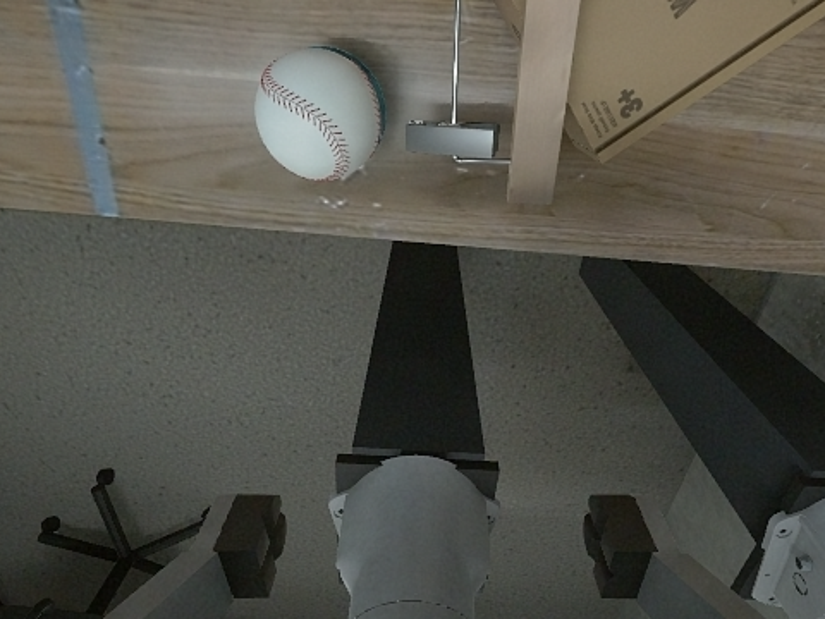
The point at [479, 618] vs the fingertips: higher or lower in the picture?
Lower.
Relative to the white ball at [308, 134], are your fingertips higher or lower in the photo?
Lower.
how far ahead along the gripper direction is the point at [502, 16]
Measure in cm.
28.5cm.
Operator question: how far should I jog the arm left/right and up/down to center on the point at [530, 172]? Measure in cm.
5.8cm to the right / 3.5cm up.
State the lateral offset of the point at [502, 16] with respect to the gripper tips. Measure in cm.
4.4cm to the right.
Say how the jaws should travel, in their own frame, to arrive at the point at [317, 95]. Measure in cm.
6.2cm to the left / 8.0cm up / 19.1cm forward.
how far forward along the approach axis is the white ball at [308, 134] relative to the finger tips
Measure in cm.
18.7cm.
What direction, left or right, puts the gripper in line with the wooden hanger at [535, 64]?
Right.
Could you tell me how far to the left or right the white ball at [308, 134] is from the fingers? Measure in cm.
6.8cm to the left.
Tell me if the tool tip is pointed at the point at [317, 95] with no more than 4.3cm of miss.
No.
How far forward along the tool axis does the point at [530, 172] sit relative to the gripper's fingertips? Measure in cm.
21.2cm.
